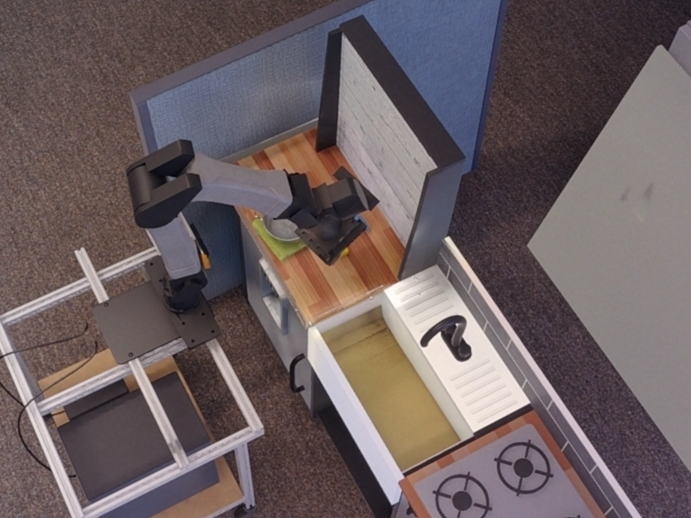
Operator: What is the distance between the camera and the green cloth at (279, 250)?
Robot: approximately 205 cm
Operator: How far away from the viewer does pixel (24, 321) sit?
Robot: approximately 254 cm
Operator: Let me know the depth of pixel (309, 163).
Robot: approximately 216 cm
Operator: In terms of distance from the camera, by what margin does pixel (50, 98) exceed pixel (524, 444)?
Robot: approximately 97 cm
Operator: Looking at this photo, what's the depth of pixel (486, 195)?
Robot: approximately 276 cm
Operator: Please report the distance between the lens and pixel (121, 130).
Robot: approximately 281 cm
